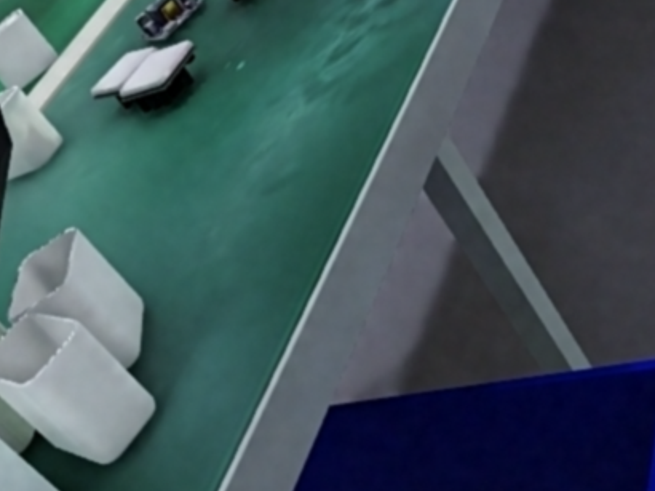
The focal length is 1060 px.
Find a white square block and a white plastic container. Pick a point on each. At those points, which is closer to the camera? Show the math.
White square block: at (155, 74), depth ≈ 56.6 cm
White plastic container: at (26, 365), depth ≈ 37.5 cm
Compare the depths: 37.5 < 56.6
Closer: white plastic container
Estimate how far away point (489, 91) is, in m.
2.088
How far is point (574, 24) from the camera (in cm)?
208.3
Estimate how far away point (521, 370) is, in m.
1.478
